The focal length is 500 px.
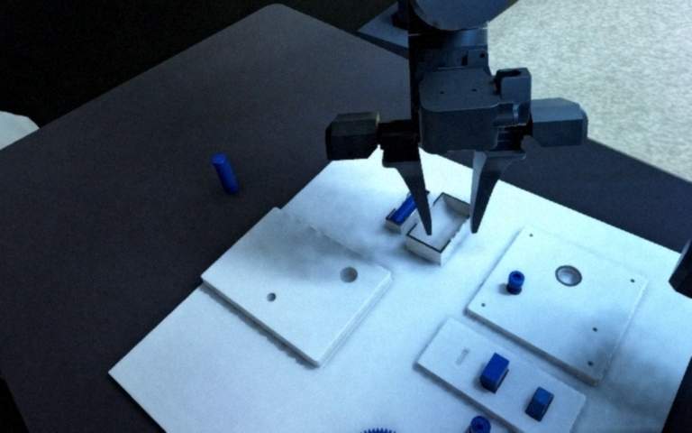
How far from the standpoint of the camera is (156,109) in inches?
27.73

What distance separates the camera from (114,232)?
55.8 cm

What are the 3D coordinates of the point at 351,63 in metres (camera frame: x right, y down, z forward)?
(0.008, -0.220, 0.718)

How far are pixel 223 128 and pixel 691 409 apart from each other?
0.57m

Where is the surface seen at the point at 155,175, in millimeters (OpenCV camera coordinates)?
(-234, -50, 612)

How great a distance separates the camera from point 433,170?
0.55 m

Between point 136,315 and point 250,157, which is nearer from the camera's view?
point 136,315

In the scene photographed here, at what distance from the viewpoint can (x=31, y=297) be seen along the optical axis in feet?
1.68

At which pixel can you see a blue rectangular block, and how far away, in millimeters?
[500,363], 375 millimeters

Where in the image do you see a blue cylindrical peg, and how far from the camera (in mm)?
(220, 160), 540 mm

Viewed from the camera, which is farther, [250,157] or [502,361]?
[250,157]

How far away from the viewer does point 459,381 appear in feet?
1.27

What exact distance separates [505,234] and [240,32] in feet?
1.86

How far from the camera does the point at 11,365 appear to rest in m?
0.46

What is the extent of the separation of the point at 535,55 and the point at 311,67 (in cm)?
170.7

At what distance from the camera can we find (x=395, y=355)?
415mm

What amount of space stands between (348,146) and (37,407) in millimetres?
352

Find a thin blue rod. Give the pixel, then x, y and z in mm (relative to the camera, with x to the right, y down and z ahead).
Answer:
(406,209), at (61, -7, 499)

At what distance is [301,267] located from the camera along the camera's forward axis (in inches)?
18.48

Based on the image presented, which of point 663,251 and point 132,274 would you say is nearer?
point 663,251

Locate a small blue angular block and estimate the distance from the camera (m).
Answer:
[541, 404], 0.353 m
